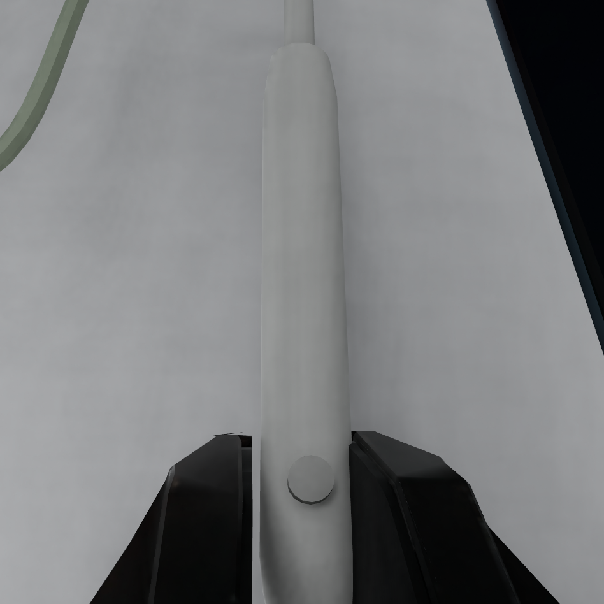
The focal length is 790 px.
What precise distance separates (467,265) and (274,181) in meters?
0.066

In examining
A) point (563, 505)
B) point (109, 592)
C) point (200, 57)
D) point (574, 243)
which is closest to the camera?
point (109, 592)

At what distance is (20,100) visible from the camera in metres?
0.180

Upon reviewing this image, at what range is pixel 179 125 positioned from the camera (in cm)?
17.9

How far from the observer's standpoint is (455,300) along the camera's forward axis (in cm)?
16.4

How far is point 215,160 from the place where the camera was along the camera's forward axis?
0.577 ft

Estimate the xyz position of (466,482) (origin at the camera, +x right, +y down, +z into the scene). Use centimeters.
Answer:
(1.6, 1.8, 7.6)

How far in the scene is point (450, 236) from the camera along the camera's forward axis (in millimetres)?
170

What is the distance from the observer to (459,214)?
0.172 metres

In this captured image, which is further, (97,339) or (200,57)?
(200,57)

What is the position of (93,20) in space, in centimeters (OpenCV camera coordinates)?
(-5.1, -6.8, 19.0)

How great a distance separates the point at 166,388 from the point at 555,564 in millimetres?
79

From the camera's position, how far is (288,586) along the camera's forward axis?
9.0 cm

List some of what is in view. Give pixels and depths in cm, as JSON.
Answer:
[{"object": "white suction pen", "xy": [297, 208], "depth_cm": 11.1}]

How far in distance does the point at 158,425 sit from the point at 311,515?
64mm

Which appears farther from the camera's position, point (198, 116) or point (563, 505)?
point (198, 116)

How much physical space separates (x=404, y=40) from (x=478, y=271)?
6.3 centimetres

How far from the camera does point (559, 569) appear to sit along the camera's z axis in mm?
142
